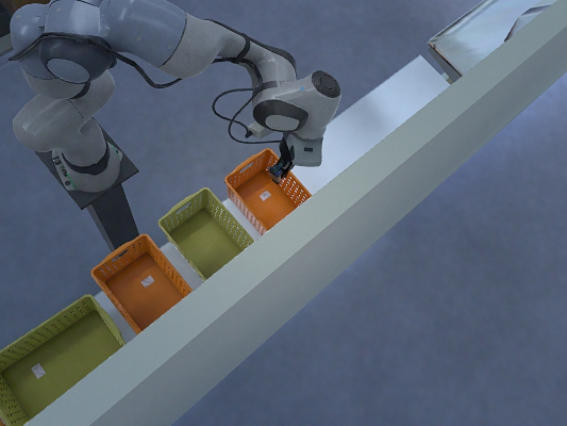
Q1. Find the distance between pixel (50, 64) and the olive-yellow basket at (193, 244). Round it. Tell me briefly.
A1. About 68 centimeters apart.

Q2. From this vantage point, how far off is pixel (31, 376)? Round it. Tell me briefly.
A2. About 120 centimeters from the camera.

Q3. Between pixel (11, 420) and the olive-yellow basket at (193, 244), which is nearer the lens? Tell me briefly.
A3. Looks like pixel (11, 420).

Q4. What's the straight distance from pixel (251, 206) over to pixel (165, 282)? Round it. Tell me briefly.
A4. 33 centimeters or so.

Q5. From this vantage point, how far off is pixel (50, 64)? Round it. Tell me briefly.
A5. Approximately 84 centimeters.

